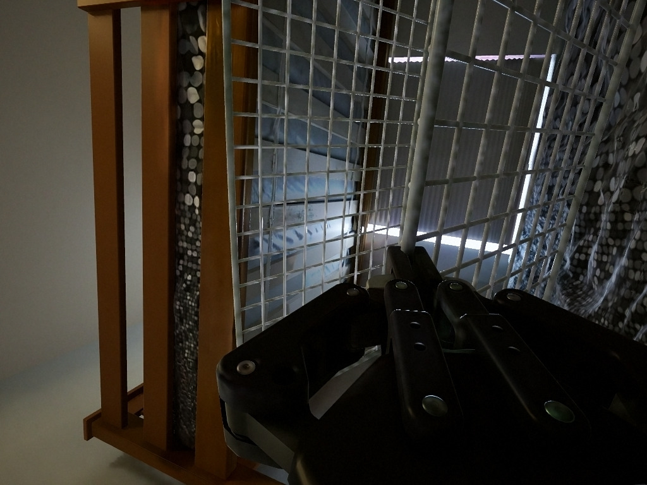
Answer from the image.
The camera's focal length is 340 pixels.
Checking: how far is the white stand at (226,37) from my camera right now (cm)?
26.0 centimetres
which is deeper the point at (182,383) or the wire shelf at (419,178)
the point at (182,383)
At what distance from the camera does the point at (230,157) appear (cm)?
29.1 centimetres
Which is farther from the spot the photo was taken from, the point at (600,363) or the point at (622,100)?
the point at (622,100)
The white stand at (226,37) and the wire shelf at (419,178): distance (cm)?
20.7 centimetres
